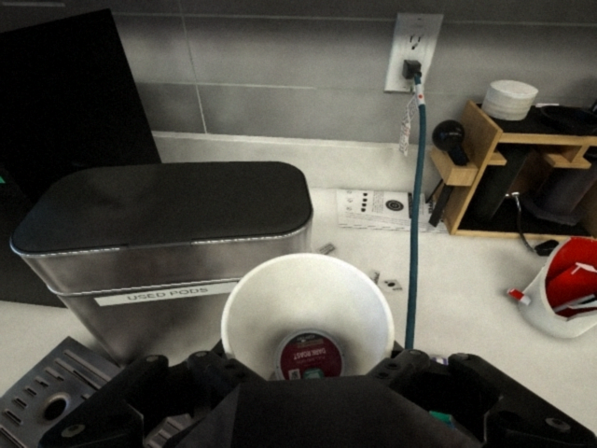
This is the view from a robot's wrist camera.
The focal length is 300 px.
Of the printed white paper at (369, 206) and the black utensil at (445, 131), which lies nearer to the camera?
The black utensil.
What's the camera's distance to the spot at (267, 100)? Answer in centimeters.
Around 55.8cm.
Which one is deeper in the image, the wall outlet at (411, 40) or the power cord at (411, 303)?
The wall outlet.
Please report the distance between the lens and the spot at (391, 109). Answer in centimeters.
Around 54.9cm.
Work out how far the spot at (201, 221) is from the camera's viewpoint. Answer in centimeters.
Around 24.1cm.
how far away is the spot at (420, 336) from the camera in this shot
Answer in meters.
Around 0.396m.
